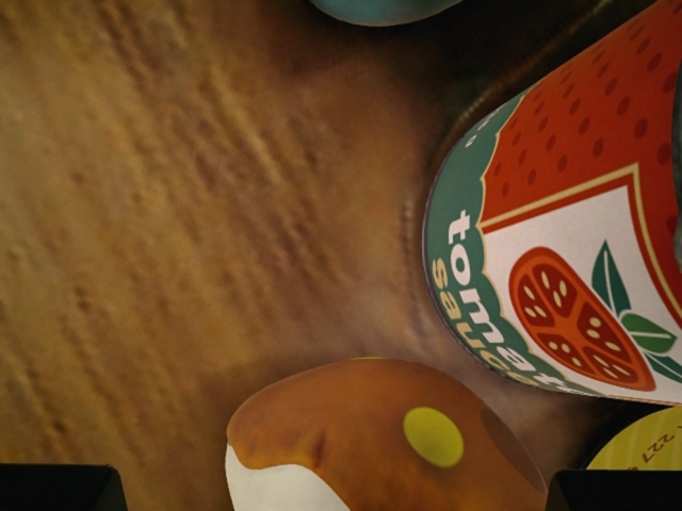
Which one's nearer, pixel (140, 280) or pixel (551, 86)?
pixel (551, 86)
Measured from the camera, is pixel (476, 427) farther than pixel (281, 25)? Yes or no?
No.
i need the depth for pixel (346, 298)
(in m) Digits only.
0.161
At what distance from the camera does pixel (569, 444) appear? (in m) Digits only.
0.168
